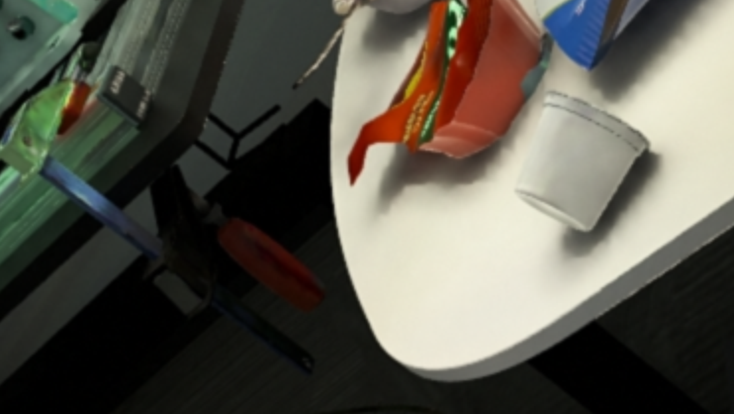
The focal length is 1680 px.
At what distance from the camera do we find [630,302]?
2204 millimetres

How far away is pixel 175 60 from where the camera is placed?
1.135 m

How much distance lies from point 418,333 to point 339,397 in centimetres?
197.1

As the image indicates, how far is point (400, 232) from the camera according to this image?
35.16 inches

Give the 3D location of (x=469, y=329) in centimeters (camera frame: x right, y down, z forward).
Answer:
(4.6, 5.5, 75.6)

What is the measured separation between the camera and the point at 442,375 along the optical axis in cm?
76.1

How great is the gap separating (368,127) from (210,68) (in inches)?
7.21

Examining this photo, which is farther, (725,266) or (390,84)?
(725,266)

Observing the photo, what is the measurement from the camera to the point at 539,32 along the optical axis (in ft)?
2.962

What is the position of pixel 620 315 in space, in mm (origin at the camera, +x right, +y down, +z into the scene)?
(330, 142, 2202)

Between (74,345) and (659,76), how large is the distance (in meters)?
0.846

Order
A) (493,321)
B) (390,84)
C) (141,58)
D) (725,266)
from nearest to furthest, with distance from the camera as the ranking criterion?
(493,321) → (390,84) → (141,58) → (725,266)

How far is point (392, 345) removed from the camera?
811 millimetres

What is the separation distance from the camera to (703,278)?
2.099 meters

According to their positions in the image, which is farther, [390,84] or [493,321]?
[390,84]

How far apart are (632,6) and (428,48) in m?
0.161

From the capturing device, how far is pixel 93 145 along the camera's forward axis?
1101 millimetres
